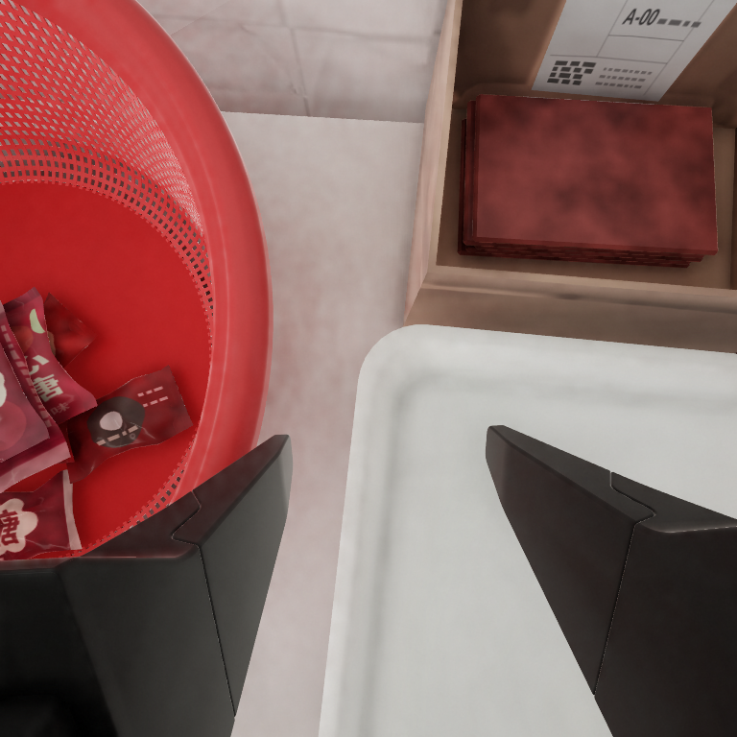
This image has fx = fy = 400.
Of the dark red block @ (566, 190) and the surface at (417, 708), the camera is farther from the dark red block @ (566, 190).
Of the surface at (259, 154) and the red candy packet @ (154, 422), the camera is farther from the surface at (259, 154).
Of the surface at (396, 241) and the surface at (156, 724), the camera is farther from the surface at (396, 241).
Of the surface at (31, 524) and the surface at (264, 155), the camera is farther from the surface at (264, 155).
In camera coordinates, the surface at (144, 214) has a depth of 248 millimetres.
The vector from the dark red block @ (566, 190) to the surface at (264, 155) has a length of 188 millimetres.
From the red candy packet @ (154, 422) to the surface at (31, 524) it is 83 millimetres.
